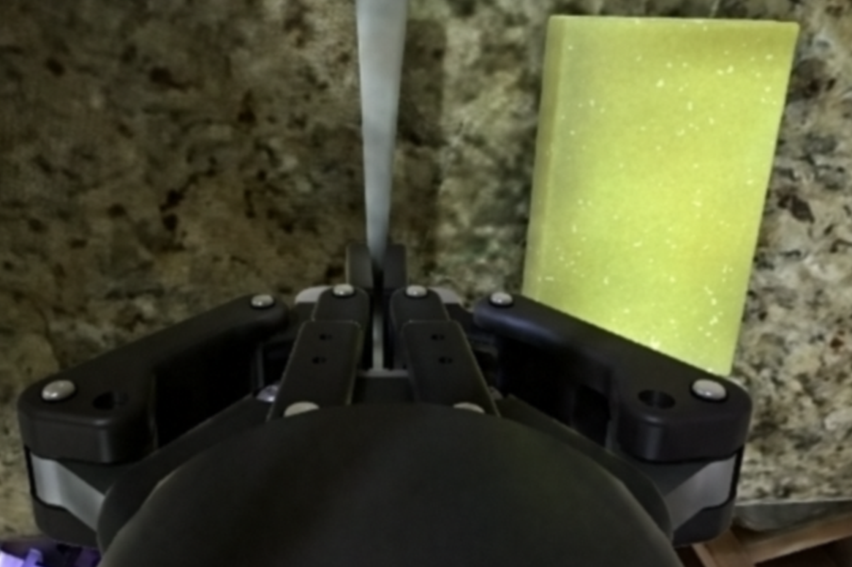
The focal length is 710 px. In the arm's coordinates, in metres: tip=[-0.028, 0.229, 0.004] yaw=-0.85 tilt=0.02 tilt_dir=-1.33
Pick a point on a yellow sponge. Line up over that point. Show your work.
Yellow sponge: at (666, 123)
Spot straight below the gripper: (373, 238)
Error right in the picture ≈ 0.087 m
Error up in the picture ≈ 0.042 m
Picture right, in the arm's axes = (cos(yaw), sin(yaw)) = (cos(-0.85), sin(-0.85)) = (0.660, -0.751)
Picture up, in the arm's axes = (-sin(yaw), cos(yaw)) = (0.751, 0.660)
Move = error right · picture right + error up · picture up = 0.087 · (0.660, -0.751) + 0.042 · (0.751, 0.660) = (0.089, -0.038) m
New position = tip + move = (-0.028, 0.229) + (0.089, -0.038) = (0.061, 0.191) m
Length of the move = √(0.089² + (-0.038)²) = 0.097 m
Lined up already (within 0.02 m)? 0.097 ≥ 0.02, so no
